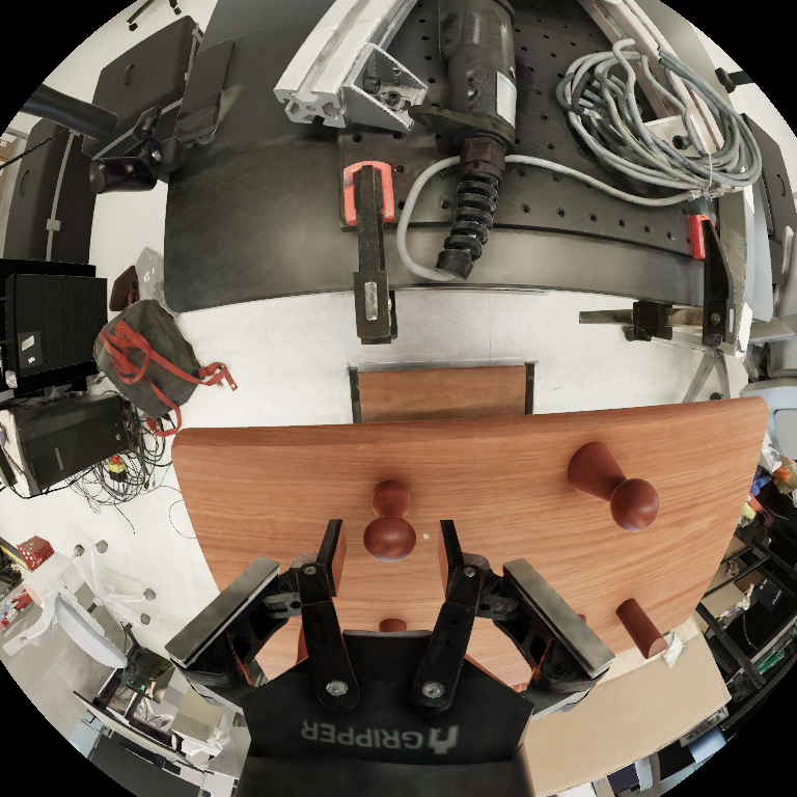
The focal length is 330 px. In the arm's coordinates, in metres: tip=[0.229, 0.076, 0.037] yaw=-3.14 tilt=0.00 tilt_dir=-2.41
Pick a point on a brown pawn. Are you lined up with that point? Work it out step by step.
Brown pawn: pixel (604, 478)
Going straight down, the gripper lands at: (392, 492)
Gap right in the image ~ 0.132 m
Gap up in the image ~ 0.019 m
Image right, in the arm's axes = (cos(yaw), sin(yaw)) = (cos(-3.14), sin(-3.14)) = (-1.000, -0.002)
Image up, in the arm's axes = (-sin(yaw), cos(yaw)) = (0.002, -1.000)
Move = gap right * image right + gap up * image up = 0.132 * (-1.000, -0.002) + 0.019 * (0.002, -1.000) = (-0.132, -0.019) m
Target = tip + move = (0.229, 0.076) + (-0.132, -0.019) = (0.097, 0.057) m
Distance to move = sqrt((-0.132)**2 + (-0.019)**2) = 0.133 m
Lined up (within 0.02 m)? 0.133 >= 0.02, so no
